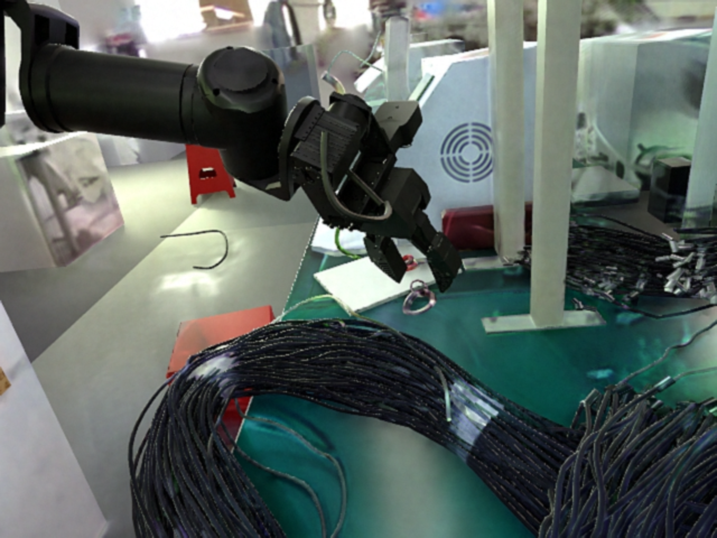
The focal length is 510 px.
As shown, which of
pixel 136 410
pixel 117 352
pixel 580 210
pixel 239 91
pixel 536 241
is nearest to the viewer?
pixel 239 91

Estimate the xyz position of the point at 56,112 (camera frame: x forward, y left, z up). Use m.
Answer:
(0.465, 0.277, 0.143)

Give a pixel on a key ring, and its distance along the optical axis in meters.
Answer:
[420,294], 0.688 meters

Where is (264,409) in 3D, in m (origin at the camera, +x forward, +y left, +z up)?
(0.520, 0.096, -0.144)

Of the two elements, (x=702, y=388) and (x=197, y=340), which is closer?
(x=702, y=388)

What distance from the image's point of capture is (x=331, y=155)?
451 mm

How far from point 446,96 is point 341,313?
35.4cm

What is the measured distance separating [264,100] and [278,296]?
2090mm

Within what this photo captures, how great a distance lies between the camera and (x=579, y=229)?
0.77m

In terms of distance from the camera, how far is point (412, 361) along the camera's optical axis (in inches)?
18.57

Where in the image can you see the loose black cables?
[707, 278]

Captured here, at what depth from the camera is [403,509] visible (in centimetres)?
39.2

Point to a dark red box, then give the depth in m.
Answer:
(467, 225), 0.791 m

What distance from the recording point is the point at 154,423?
0.44m

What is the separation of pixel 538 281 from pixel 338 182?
0.25 metres

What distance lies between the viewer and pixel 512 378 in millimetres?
519

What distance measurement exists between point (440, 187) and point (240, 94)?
43.6 cm

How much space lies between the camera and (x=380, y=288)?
2.362ft

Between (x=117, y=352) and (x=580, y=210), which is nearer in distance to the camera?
(x=580, y=210)

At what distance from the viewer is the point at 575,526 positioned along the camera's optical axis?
26.8cm
